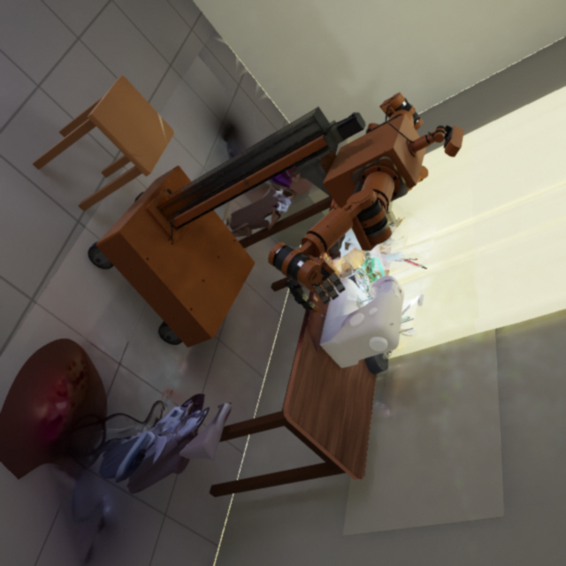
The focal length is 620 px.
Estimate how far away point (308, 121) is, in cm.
223.1
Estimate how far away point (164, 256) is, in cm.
264.0
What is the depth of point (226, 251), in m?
2.991
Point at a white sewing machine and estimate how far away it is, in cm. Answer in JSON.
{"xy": [352, 328], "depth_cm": 239.4}
